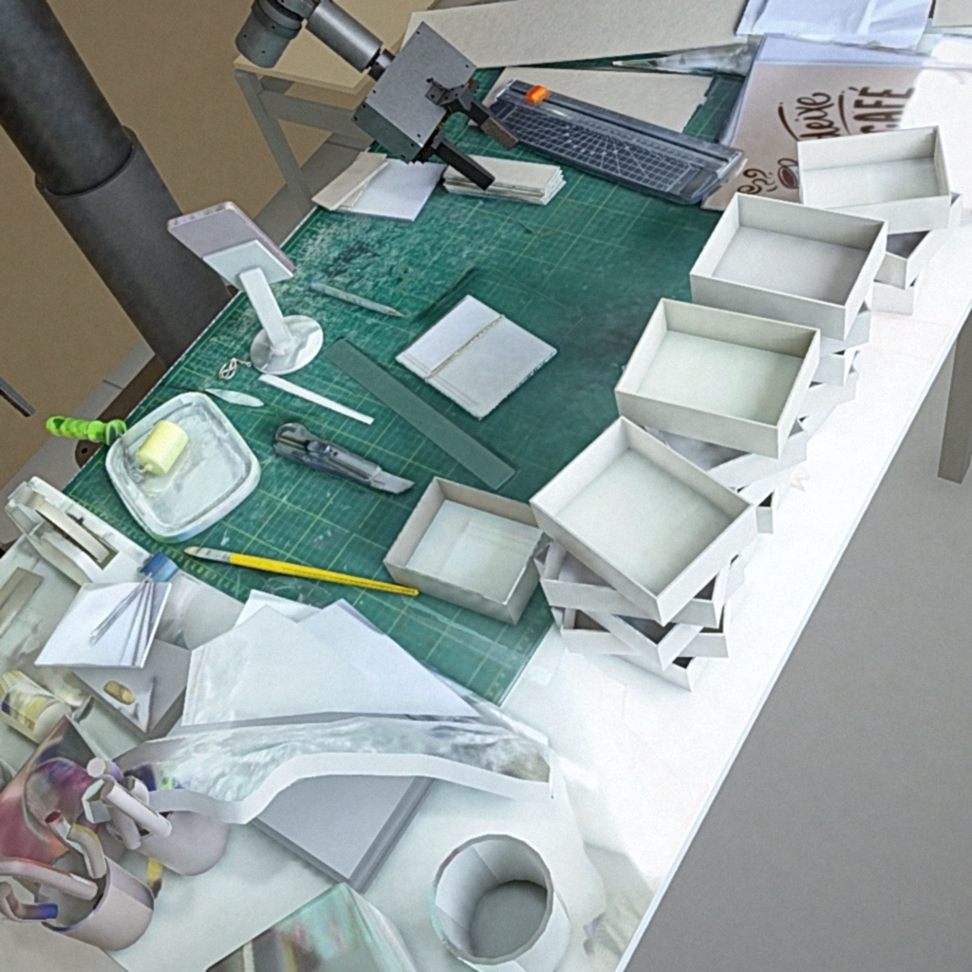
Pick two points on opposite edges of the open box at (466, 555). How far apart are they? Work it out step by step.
Actual span ≈ 11.1 cm
Opposite edges: (450, 601), (489, 492)
Span in the image = sqrt((489 - 450)^2 + (601 - 492)^2) = 116 px
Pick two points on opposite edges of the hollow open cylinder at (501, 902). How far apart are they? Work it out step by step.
Actual span ≈ 9.8 cm
Opposite edges: (429, 902), (563, 902)
Span in the image = 563 - 429 = 134 px
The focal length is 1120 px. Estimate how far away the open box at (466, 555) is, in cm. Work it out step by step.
Distance from the camera = focal length * actual span / span in the image = 1120 * 11.1 / 116 = 107.2 cm
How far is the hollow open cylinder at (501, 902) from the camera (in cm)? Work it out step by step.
Distance from the camera = focal length * actual span / span in the image = 1120 * 9.8 / 134 = 81.9 cm
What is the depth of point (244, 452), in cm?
121.9
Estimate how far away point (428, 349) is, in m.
1.242
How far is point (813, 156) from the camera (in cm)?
113.9
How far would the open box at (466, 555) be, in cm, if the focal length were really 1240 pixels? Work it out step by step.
Distance from the camera = focal length * actual span / span in the image = 1240 * 11.1 / 116 = 118.7 cm
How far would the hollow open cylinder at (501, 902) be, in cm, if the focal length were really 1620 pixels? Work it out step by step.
Distance from the camera = focal length * actual span / span in the image = 1620 * 9.8 / 134 = 118.5 cm
